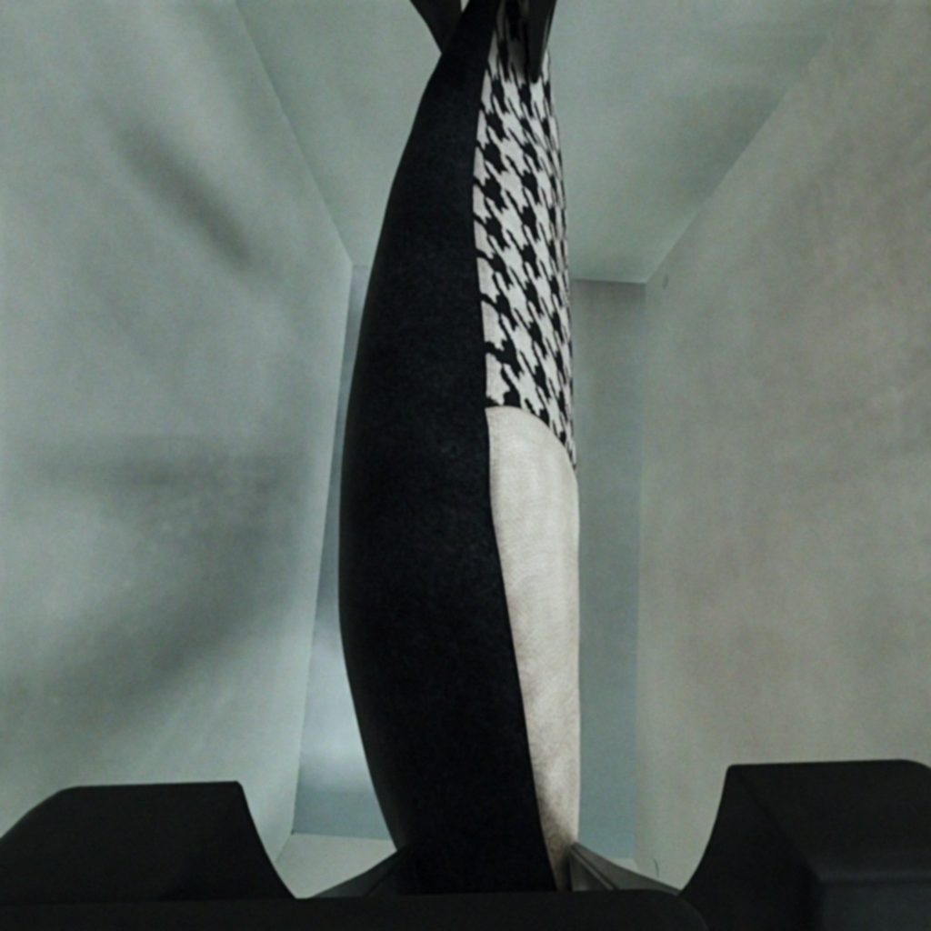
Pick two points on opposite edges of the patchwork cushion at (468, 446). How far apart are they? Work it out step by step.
Actual size ≈ 9.6 cm
Endpoints: (342, 447), (574, 446)
Size in the image = √((574 − 342)² + (447 − 446)²) = 232 px
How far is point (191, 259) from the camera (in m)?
0.298
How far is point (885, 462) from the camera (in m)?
0.256
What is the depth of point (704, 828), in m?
0.412
